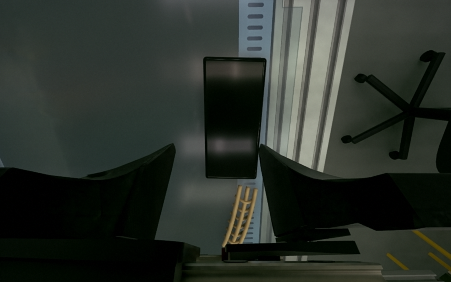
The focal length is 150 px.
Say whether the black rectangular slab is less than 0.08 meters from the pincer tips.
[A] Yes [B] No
[A] Yes

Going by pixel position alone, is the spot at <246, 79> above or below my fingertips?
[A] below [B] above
[B] above

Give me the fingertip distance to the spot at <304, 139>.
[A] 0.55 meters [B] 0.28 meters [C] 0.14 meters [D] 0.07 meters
[C] 0.14 meters

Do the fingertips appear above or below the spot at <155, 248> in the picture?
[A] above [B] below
[A] above

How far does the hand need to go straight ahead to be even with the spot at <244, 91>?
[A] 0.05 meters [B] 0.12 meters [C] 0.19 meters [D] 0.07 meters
[D] 0.07 meters

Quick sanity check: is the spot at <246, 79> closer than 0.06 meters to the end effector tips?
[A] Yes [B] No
[B] No

